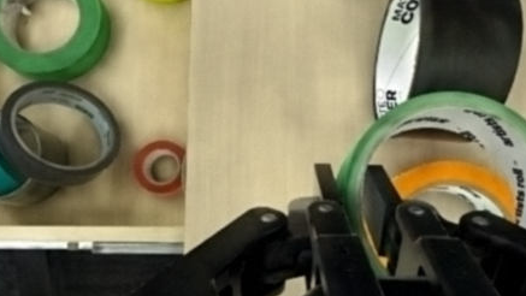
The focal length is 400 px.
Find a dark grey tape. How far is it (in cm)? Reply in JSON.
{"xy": [95, 108], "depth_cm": 38.8}
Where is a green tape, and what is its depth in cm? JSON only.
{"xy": [489, 124], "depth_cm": 16.7}
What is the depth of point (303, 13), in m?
0.275
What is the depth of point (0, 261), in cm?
107.5
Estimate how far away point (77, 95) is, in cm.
37.8
